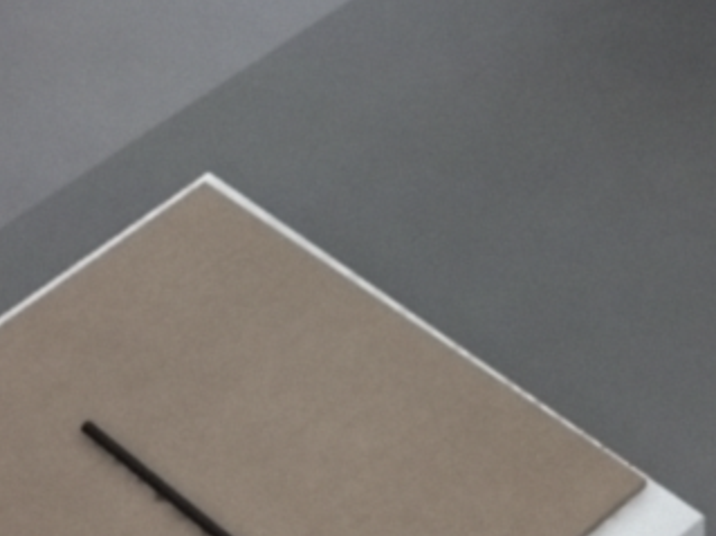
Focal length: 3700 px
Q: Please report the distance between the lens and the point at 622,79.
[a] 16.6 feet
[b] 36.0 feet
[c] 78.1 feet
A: [a]
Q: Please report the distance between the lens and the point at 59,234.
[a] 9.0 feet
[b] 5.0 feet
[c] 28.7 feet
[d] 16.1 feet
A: [d]
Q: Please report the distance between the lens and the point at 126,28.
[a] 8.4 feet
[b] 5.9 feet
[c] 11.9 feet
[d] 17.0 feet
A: [d]
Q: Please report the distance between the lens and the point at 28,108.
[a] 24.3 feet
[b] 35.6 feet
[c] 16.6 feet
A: [c]
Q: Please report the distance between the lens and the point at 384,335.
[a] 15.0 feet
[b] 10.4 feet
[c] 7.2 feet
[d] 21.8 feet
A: [a]
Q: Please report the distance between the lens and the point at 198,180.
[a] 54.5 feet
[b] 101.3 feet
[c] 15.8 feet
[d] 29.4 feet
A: [c]
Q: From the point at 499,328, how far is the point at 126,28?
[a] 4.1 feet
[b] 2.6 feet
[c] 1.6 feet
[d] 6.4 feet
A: [b]
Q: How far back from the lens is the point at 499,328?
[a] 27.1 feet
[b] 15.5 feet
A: [b]
